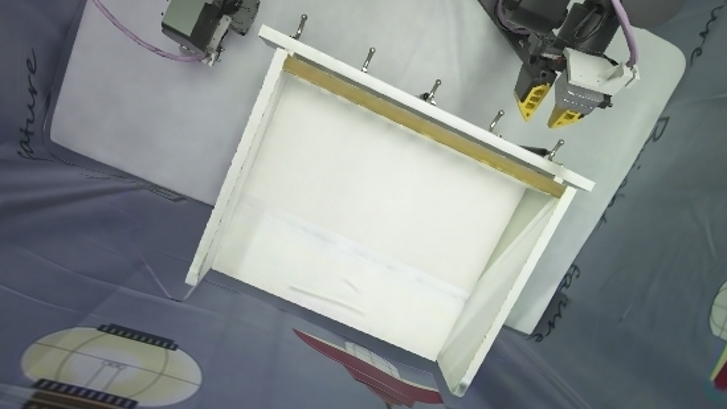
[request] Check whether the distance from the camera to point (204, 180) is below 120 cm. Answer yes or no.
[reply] Yes
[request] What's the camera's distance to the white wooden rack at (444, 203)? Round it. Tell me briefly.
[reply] The camera is 53 cm from the white wooden rack at (444, 203).
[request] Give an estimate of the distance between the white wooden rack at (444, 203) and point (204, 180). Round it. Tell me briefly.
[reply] About 49 cm, straight-line.
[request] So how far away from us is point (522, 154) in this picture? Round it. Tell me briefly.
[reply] It's about 47 cm away.
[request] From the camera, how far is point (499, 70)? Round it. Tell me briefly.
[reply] 83 cm, roughly.
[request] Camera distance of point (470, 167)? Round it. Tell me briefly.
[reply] Roughly 53 cm from the viewpoint.
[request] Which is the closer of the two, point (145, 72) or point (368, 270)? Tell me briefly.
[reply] Point (368, 270) is in front.
